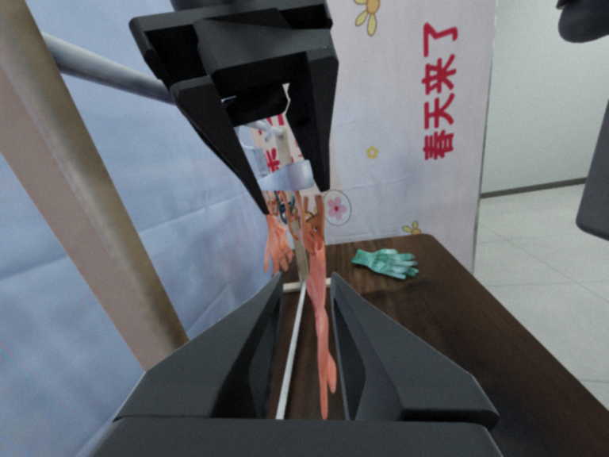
Operator: For this image, is the green glove at pixel [385, 266] less than 100 centimeters away from the camera? (yes/no)
Robot: Yes
Operator: Would the spot at pixel [314, 38] be more than 20 centimeters from the camera in this shot? (yes/no)
Robot: No
Operator: Is the white plastic hanger at pixel [304, 176] nearer than 7.6 centimeters to the camera or not? (yes/no)
Robot: No
Operator: Is the distance from the camera to the wooden drying rack at pixel [99, 255] smaller than the distance from the camera to the orange glove at pixel [314, 278]? (yes/no)
Robot: Yes
Operator: What's the range from the camera to the spot at pixel [517, 397]? (in cm)
Robot: 27.8
